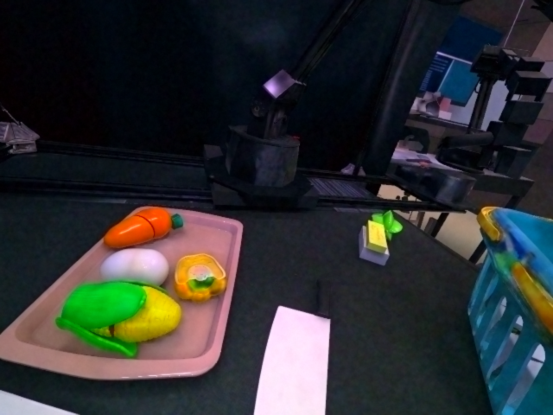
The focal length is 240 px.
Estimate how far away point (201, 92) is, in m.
0.540
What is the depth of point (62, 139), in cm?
48.1
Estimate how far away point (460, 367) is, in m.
0.231
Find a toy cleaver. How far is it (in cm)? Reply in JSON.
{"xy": [286, 382], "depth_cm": 18.3}
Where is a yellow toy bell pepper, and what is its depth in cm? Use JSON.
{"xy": [191, 271], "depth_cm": 23.7}
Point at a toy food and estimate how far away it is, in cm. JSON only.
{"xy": [123, 236], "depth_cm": 26.4}
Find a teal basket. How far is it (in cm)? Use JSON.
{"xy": [529, 291], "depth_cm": 15.0}
